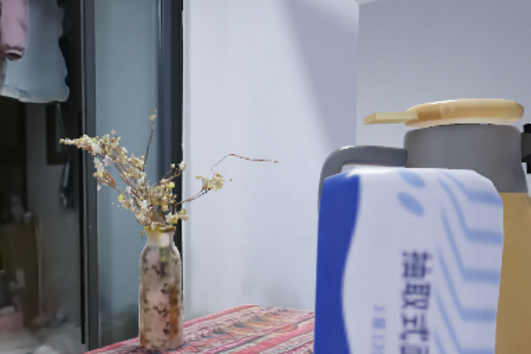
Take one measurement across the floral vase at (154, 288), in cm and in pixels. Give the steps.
Real size ≈ 6.4 cm
Opposite edges: (140, 288), (181, 288)
Apparent size = 181 - 140 = 41 px
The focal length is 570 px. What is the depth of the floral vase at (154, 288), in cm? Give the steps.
Distance from the camera = focal length * real size / apparent size = 570 * 6.4 / 41 = 89.0 cm
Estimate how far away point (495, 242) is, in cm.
24.2
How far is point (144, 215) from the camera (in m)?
0.854
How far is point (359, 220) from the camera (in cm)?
24.4
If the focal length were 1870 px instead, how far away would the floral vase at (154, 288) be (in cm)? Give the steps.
Distance from the camera = focal length * real size / apparent size = 1870 * 6.4 / 41 = 291.9 cm
